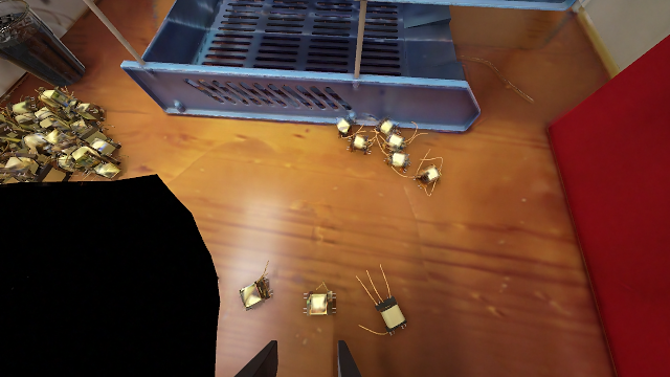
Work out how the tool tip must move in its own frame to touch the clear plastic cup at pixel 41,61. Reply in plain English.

Using the gripper's own axes, the move from the fingertips to the clear plastic cup at pixel 41,61 is 298 millimetres to the left, 196 millimetres up and 153 millimetres forward.

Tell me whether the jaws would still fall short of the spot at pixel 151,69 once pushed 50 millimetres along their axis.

yep

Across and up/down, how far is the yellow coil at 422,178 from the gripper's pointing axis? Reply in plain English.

The in-plane displacement from the gripper axis to the yellow coil at 422,178 amounts to 98 millimetres to the right and 74 millimetres up.

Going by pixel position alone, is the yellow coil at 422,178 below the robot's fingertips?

Nope.

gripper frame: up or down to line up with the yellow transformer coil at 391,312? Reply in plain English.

For pointing at the yellow transformer coil at 391,312, the required vertical shift in the gripper frame is down.

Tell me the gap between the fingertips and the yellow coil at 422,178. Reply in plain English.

Something like 169 millimetres.

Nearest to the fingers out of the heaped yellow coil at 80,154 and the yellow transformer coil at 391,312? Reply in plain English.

The yellow transformer coil sits closer.

